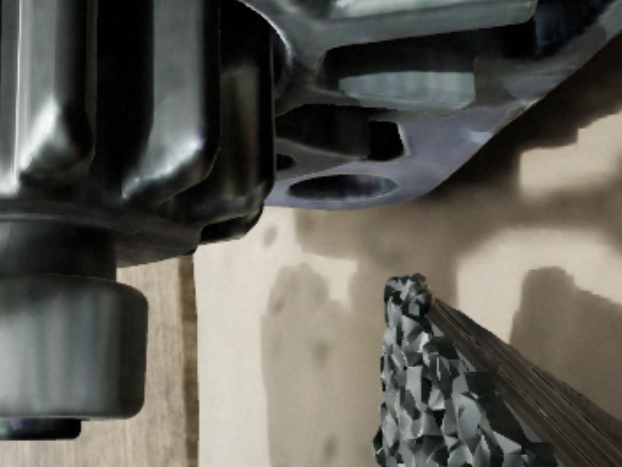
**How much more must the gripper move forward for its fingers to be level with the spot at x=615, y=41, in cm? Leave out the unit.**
4.6

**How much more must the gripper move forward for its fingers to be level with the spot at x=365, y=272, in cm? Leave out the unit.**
5.4

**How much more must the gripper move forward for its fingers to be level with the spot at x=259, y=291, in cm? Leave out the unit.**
6.9

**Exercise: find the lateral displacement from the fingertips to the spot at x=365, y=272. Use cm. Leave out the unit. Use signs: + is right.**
3.8

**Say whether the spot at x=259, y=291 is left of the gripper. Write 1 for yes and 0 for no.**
0

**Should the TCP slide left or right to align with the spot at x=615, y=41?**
right

